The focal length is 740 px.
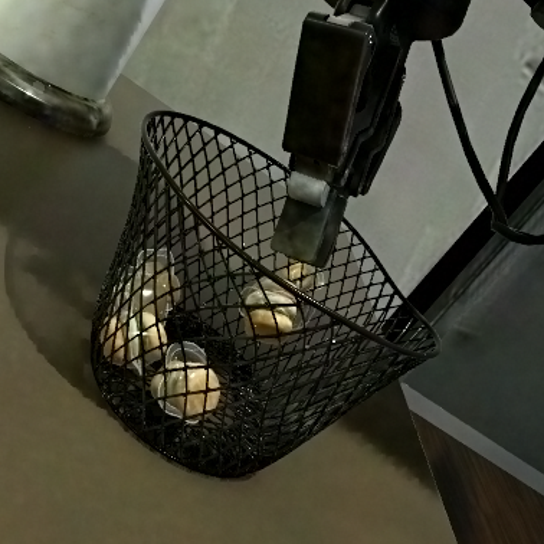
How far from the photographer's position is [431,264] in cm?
163.3

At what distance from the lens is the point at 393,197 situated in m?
1.574

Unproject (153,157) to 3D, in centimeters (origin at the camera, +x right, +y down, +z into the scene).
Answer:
(-5.1, -4.9, 32.3)

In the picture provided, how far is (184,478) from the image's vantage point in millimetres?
340

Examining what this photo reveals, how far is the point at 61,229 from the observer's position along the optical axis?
1.534 ft

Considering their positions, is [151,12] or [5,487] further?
[151,12]

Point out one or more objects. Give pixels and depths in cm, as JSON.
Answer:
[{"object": "paper towel holder", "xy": [58, 102], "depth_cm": 60.3}, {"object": "black mesh basket", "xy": [125, 246], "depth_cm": 35.6}]

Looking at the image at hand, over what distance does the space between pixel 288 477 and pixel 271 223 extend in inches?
16.60

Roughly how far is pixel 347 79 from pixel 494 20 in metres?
1.276

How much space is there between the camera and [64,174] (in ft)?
1.777

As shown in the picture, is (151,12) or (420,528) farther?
(151,12)

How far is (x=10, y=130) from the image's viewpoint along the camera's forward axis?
547mm

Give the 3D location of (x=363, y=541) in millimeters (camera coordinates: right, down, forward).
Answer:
(49, 144, 391)

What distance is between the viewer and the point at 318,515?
1.262ft

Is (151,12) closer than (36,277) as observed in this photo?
No

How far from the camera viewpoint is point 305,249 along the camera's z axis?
0.344 meters

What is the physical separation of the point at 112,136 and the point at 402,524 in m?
0.436

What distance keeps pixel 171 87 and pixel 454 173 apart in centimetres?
60.6
